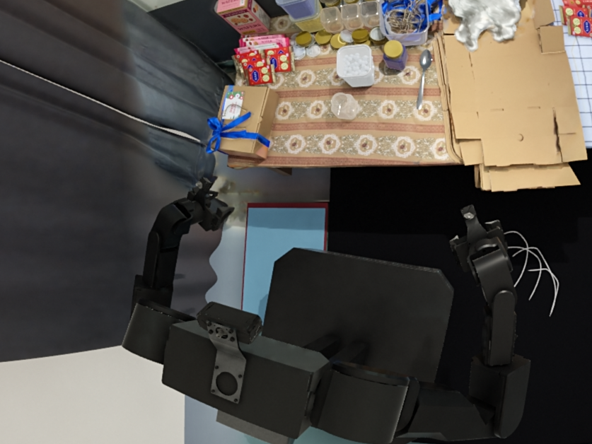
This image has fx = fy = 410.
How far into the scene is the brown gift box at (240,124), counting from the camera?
Somewhere near 1265mm.
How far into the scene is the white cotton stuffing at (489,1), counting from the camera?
Somewhere near 956mm.
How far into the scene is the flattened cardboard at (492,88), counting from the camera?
Somewhere near 1034mm.
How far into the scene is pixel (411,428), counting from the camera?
Somewhere near 571mm.
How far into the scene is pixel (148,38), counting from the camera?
Somewhere near 1294mm.
